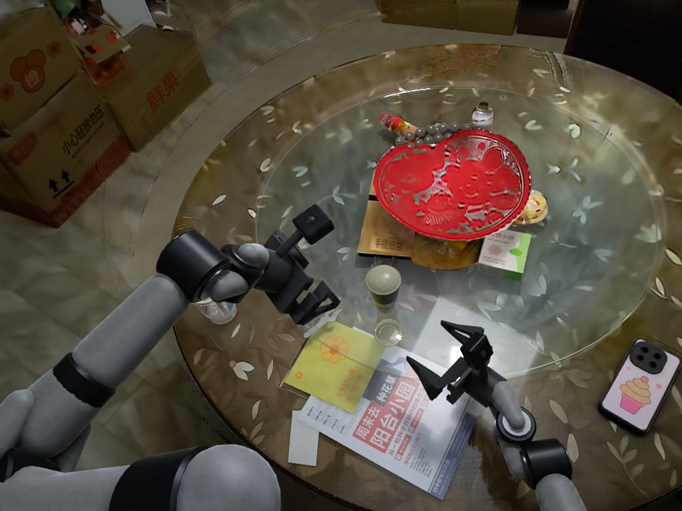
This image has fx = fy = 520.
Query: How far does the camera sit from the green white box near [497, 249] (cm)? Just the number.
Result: 105.1
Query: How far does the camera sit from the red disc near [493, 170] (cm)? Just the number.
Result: 109.1
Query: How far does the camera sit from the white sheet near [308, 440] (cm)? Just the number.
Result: 91.9
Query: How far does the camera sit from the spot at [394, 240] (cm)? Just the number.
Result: 111.9
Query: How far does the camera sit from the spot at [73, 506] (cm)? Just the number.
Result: 40.0
